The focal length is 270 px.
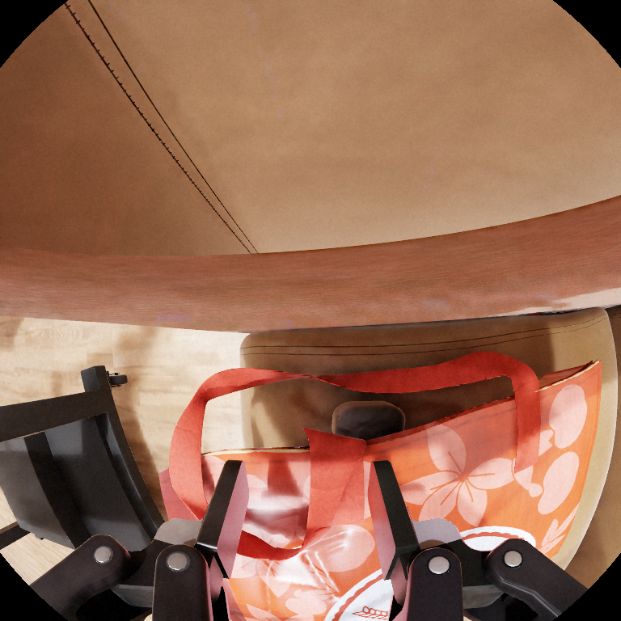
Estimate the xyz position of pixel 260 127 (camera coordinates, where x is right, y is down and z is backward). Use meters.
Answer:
(-0.027, -0.098, -0.121)

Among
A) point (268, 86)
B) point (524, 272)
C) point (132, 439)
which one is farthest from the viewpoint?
point (132, 439)

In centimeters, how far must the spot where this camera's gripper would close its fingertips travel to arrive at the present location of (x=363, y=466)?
3.6

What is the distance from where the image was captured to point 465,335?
0.600 ft

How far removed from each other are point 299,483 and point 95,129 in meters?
0.18

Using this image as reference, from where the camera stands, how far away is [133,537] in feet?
1.46

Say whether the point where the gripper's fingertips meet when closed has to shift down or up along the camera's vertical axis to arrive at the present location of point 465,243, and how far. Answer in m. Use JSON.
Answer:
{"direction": "up", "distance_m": 0.064}

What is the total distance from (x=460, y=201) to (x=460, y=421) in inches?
7.61

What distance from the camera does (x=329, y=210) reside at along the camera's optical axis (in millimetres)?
236

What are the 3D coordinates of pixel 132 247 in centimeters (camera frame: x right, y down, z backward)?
(-7.9, -2.8, -10.0)

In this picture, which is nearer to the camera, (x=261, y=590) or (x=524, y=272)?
(x=524, y=272)

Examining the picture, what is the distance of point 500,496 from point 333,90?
23.4 centimetres

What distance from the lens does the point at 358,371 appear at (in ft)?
0.58

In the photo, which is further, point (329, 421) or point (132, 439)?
point (132, 439)

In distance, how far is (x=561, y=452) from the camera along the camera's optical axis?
10.3cm

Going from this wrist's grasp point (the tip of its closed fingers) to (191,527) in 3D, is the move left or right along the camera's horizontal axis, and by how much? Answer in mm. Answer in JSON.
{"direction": "left", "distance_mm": 31}

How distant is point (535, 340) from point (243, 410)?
273 mm

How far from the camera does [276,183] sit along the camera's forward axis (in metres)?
0.18

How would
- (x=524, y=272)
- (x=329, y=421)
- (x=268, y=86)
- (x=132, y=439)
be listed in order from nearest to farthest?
(x=524, y=272), (x=268, y=86), (x=329, y=421), (x=132, y=439)

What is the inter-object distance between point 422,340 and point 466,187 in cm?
13.3

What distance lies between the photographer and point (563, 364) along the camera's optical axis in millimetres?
179

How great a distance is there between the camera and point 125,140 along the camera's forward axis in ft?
0.27

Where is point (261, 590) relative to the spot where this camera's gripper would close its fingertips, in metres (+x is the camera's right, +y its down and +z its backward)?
(-0.030, 0.114, -0.018)

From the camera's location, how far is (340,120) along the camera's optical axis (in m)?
0.12

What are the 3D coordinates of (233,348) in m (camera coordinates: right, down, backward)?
(-0.189, 0.092, -0.643)

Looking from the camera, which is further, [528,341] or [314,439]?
[528,341]

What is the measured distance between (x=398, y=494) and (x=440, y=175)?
202mm
